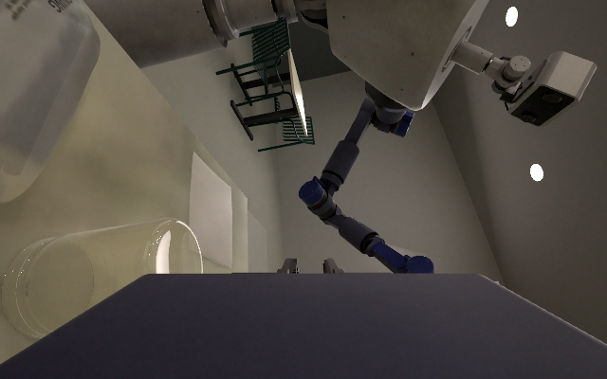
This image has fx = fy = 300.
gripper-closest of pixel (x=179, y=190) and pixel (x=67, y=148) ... pixel (x=67, y=148)
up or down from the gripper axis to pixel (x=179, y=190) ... up
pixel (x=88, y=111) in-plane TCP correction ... 272 mm left and 143 mm up
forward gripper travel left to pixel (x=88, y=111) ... 181 mm
